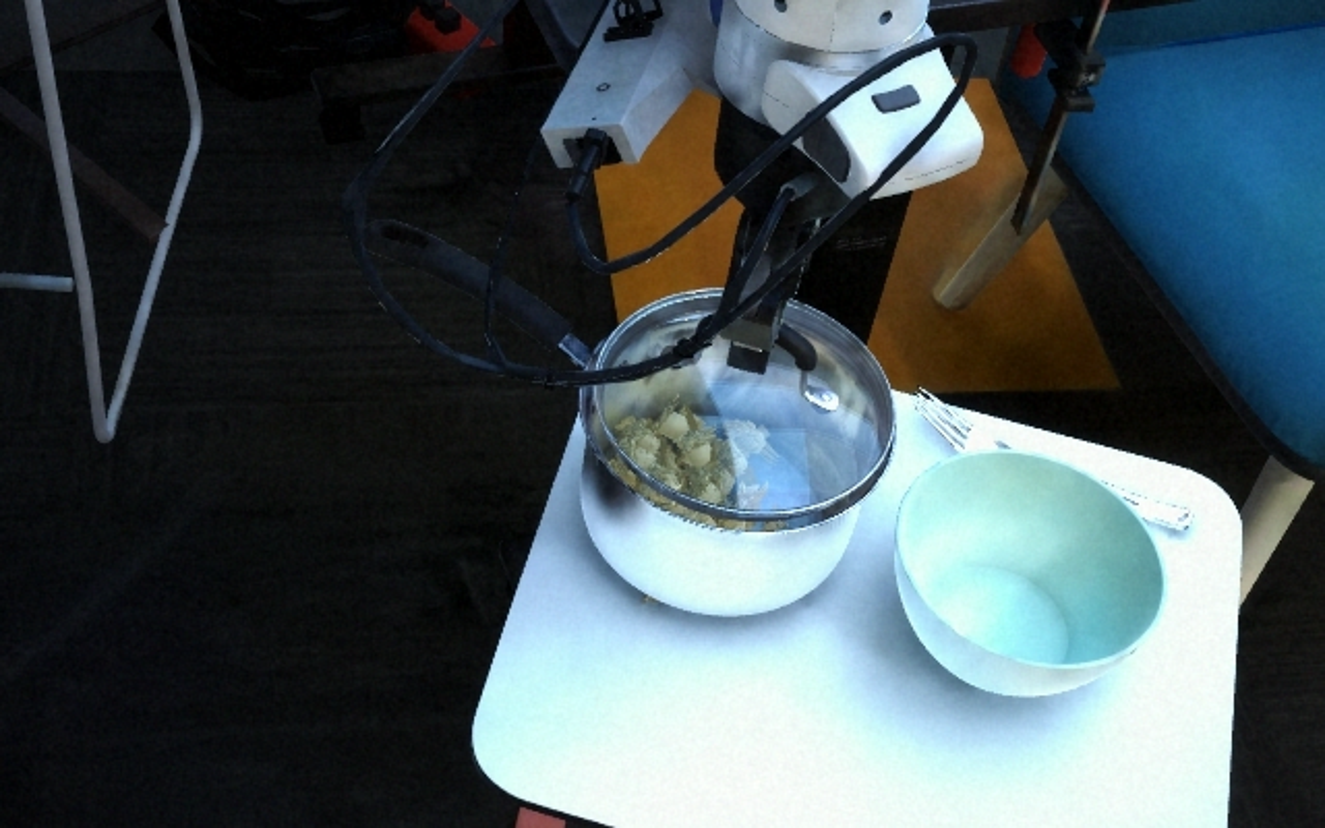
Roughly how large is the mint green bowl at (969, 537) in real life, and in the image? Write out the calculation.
Physical size ~ 15.3 cm
Opposite edges: (896, 571), (1167, 571)
Size in pixels = 1167 - 896 = 271 px
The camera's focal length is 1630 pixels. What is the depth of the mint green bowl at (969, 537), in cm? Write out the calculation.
Distance = focal length * physical size / size in pixels = 1630 * 15.3 / 271 = 92.0 cm
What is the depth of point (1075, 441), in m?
1.054
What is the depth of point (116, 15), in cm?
220.2
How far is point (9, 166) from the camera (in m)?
2.009
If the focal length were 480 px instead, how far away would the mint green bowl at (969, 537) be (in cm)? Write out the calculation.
Distance = focal length * physical size / size in pixels = 480 * 15.3 / 271 = 27.1 cm
